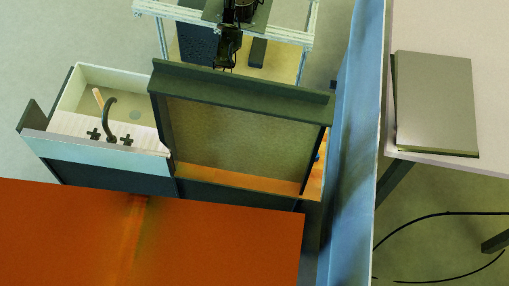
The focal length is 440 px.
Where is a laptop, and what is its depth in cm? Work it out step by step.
Location: (426, 107)
Opposite edges: (393, 107), (474, 101)
Size in the image = √((474 - 393)² + (107 - 101)²) = 81 px
Real size ≈ 22.2 cm
Depth = focal length × real size / size in the image = 440 × 22.2 / 81 = 120.6 cm
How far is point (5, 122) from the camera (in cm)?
170.3
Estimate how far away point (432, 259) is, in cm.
171.0
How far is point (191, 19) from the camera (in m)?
1.278
